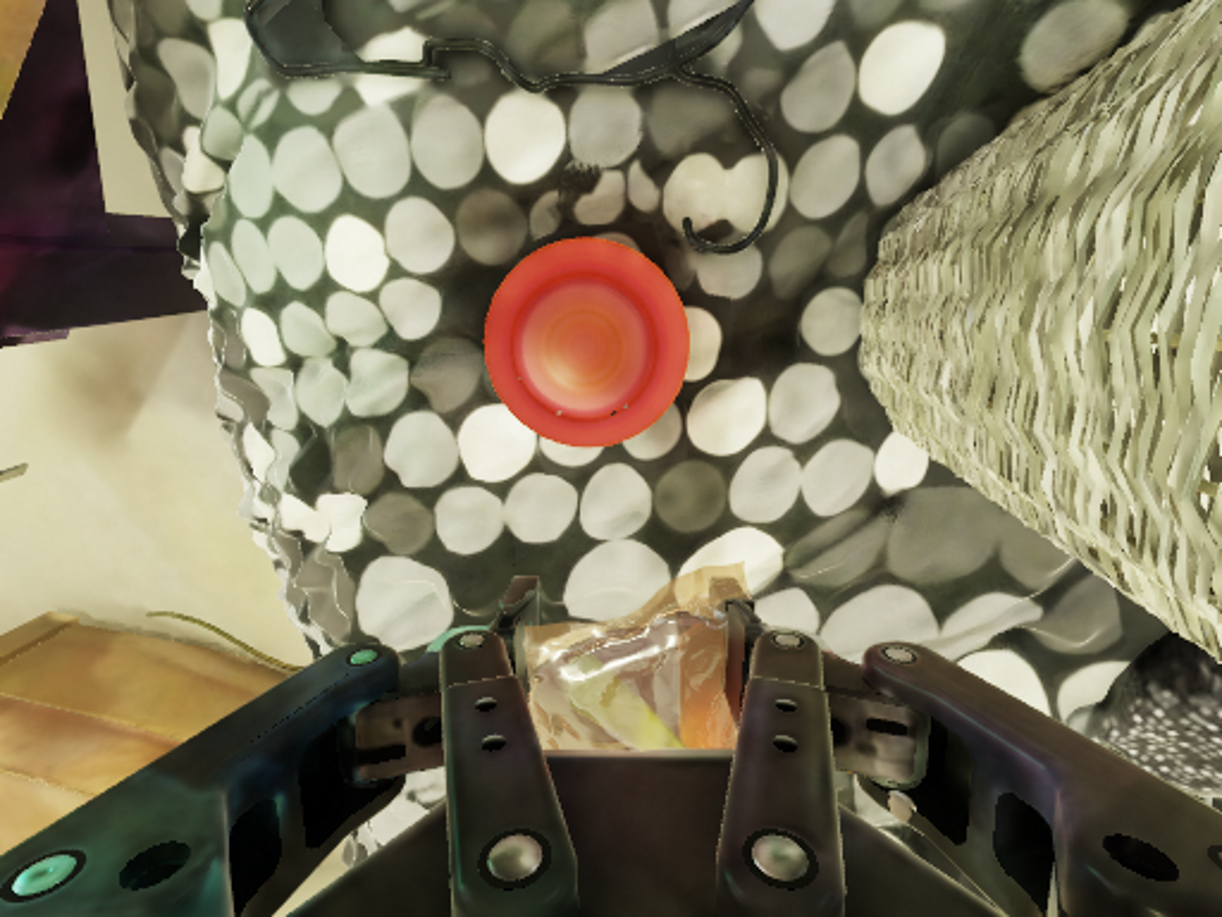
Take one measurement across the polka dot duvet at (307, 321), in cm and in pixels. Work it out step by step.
True size ≈ 23.4 cm
Edge pixels: (273, 177), (356, 529)
Size in the image = √((356 − 273)² + (529 − 177)²) = 362 px
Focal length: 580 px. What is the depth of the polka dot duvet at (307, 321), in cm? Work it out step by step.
Distance from the camera = focal length × true size / size in the image = 580 × 23.4 / 362 = 37.5 cm
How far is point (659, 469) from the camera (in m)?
0.386
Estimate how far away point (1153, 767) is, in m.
0.393
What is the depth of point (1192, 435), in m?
0.137
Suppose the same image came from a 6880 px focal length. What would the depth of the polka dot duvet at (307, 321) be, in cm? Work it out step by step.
Distance from the camera = focal length × true size / size in the image = 6880 × 23.4 / 362 = 444.7 cm
